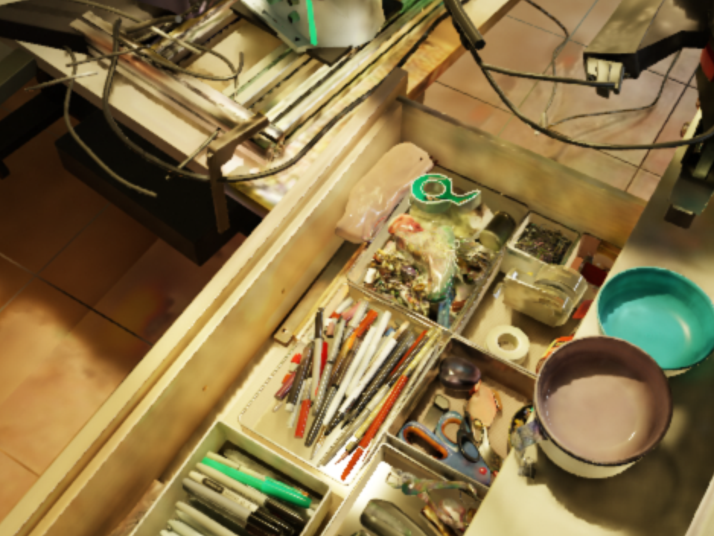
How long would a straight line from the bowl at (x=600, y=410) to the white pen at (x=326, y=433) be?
32.1 centimeters

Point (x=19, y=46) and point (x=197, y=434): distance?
70.5 centimeters

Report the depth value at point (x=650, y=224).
93.4 centimeters

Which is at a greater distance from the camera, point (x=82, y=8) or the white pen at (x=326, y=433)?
point (x=82, y=8)

